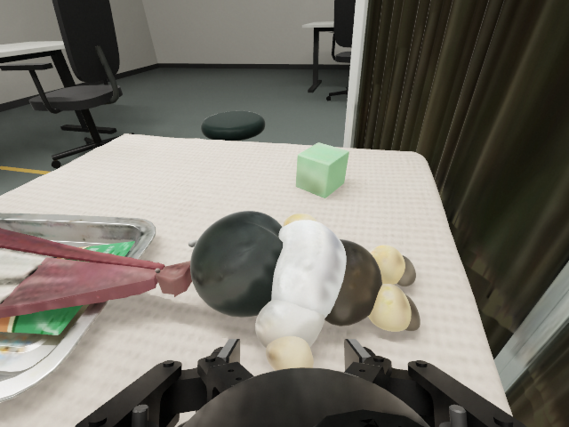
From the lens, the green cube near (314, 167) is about 15.0 inches away.
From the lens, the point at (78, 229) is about 13.1 inches away.
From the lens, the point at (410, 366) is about 5.4 inches away.
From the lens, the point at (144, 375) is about 4.9 inches away.
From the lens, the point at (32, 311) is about 8.6 inches away.
